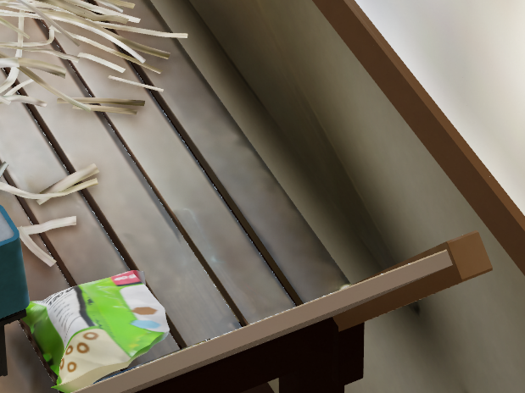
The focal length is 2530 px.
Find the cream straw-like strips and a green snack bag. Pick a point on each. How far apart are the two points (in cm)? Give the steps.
Cream straw-like strips: pixel (64, 14), depth: about 266.7 cm
Green snack bag: pixel (93, 324), depth: about 229.7 cm
Offset across the image: about 33.2 cm
Depth offset = 266.7 - 229.7 = 37.0 cm
Straight-line distance = sqrt(offset across the image^2 + depth offset^2) = sqrt(33.2^2 + 37.0^2) = 49.7 cm
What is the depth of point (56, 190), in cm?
252.1
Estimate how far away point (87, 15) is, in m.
2.688
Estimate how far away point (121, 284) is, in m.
2.365
